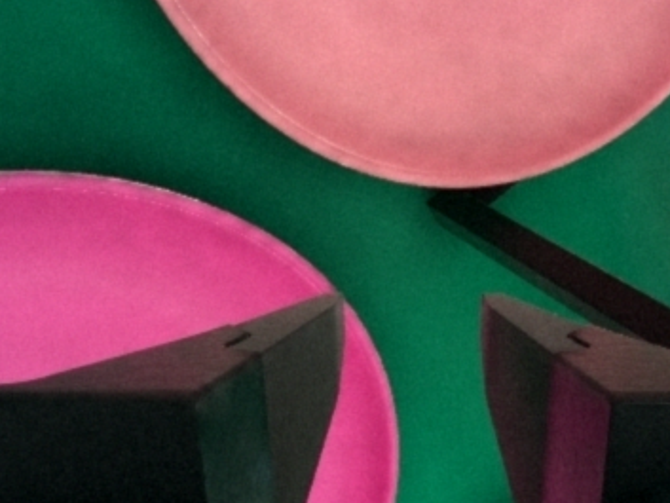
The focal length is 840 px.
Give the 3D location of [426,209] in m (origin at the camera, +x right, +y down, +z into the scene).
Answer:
(0.028, -0.013, 0.255)

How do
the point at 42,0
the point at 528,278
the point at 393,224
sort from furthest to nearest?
the point at 393,224, the point at 528,278, the point at 42,0

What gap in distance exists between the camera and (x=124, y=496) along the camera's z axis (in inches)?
3.38

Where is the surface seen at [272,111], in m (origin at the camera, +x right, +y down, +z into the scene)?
(-0.014, -0.031, 0.187)

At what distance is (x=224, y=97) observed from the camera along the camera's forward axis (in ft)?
0.710

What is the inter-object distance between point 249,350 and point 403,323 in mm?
167

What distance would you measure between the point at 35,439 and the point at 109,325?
13.9cm

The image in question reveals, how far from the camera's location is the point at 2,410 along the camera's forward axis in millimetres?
83

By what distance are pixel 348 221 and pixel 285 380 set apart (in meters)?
0.136

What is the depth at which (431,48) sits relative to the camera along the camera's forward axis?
228 mm

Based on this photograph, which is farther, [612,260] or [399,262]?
[612,260]

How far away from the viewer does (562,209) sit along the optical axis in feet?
0.912

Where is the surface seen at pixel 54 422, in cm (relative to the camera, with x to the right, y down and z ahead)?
(-2.6, 1.6, 8.3)

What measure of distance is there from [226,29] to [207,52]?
0.77 inches

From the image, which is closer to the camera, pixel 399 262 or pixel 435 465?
pixel 399 262

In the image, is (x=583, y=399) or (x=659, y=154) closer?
(x=583, y=399)

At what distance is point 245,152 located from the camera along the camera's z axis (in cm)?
22.4

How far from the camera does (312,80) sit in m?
0.210

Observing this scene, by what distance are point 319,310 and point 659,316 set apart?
0.084 metres

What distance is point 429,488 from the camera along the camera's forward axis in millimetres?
299

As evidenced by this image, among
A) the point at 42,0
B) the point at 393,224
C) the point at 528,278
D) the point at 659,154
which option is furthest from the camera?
the point at 659,154

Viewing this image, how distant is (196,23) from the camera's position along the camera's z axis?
0.604 ft

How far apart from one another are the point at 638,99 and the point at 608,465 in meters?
0.181
